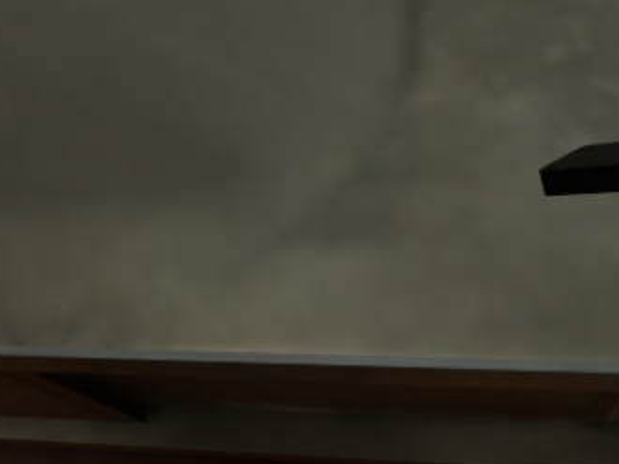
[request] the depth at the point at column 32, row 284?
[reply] The range from the camera to the point at column 32, row 284 is 54.0 centimeters.
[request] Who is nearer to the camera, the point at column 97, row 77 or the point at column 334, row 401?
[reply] The nearer to the camera, of the point at column 97, row 77 and the point at column 334, row 401, is the point at column 97, row 77.
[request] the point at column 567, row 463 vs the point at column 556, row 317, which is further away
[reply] Of the point at column 567, row 463 and the point at column 556, row 317, the one sitting further away is the point at column 567, row 463.
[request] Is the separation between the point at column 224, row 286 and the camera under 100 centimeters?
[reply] yep
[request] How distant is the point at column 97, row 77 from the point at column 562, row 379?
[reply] Measured in 3D, the distance from the point at column 562, row 379 to the point at column 97, row 77 is 32.2 centimeters.
